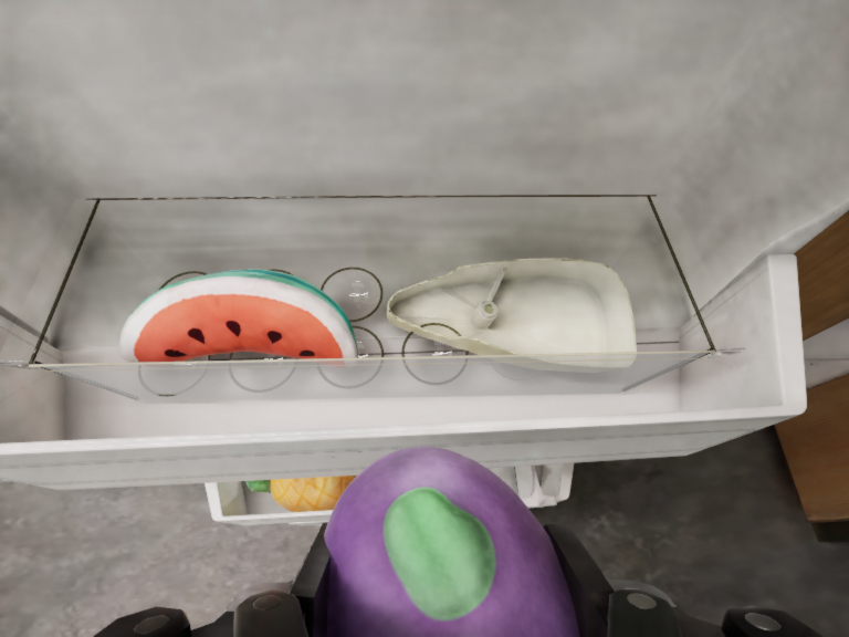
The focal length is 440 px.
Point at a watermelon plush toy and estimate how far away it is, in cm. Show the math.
Position in the image: (196, 314)
Opposite edges: (128, 317), (344, 312)
Span in pixels = sqrt((344 - 128)**2 + (317 - 312)**2) = 216 px
True span ~ 11.6 cm
Depth = focal length * true span / span in pixels = 440 * 11.6 / 216 = 23.6 cm
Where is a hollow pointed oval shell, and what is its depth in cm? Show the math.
Position in the image: (576, 299)
Opposite edges: (387, 309), (631, 304)
Span in pixels = sqrt((631 - 387)**2 + (309 - 304)**2) = 244 px
True span ~ 15.2 cm
Depth = focal length * true span / span in pixels = 440 * 15.2 / 244 = 27.4 cm
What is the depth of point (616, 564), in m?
1.315
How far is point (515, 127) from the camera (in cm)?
26.0
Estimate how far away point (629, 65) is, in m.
0.231
